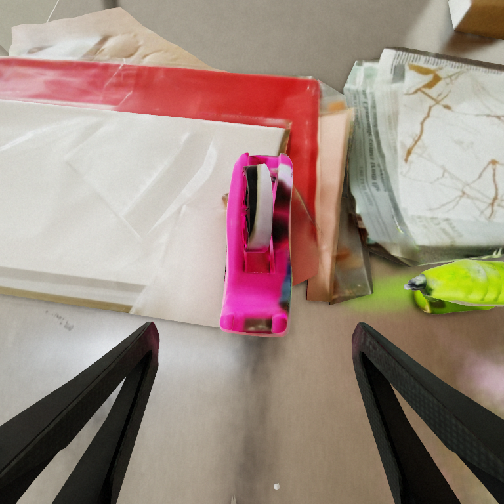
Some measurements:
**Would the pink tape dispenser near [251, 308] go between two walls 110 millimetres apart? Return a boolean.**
true

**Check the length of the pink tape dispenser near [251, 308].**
192 millimetres

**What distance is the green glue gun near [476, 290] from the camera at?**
162 millimetres

